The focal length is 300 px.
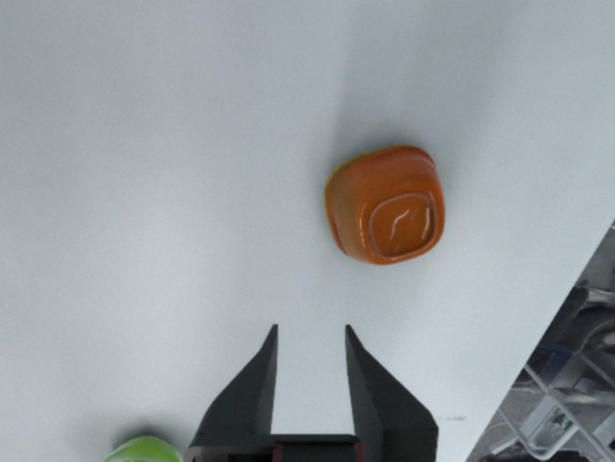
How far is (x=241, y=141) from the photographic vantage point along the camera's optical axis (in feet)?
0.753

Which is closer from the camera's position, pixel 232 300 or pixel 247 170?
pixel 247 170

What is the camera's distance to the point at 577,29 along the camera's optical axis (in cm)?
22.4

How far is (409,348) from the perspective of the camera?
1.129 ft

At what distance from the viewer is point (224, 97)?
0.707 ft

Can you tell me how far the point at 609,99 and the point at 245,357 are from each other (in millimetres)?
399

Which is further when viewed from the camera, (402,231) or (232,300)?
(232,300)

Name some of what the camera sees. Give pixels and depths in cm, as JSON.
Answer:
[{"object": "small orange dish", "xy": [370, 228], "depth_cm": 22.1}]

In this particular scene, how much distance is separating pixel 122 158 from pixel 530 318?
433 mm

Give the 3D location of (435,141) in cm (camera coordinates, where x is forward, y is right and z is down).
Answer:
(24.7, 10.3, -7.2)

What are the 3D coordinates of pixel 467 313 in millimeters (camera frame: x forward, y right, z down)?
(332, 173, 89)

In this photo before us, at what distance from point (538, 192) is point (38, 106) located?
402 mm

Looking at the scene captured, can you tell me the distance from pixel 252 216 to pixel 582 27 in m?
0.282

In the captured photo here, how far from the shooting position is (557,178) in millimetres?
274

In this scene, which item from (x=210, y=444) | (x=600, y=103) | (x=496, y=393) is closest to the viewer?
(x=210, y=444)

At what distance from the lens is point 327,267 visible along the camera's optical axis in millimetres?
286

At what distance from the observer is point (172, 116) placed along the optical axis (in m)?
0.216

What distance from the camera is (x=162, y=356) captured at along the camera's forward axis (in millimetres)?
309
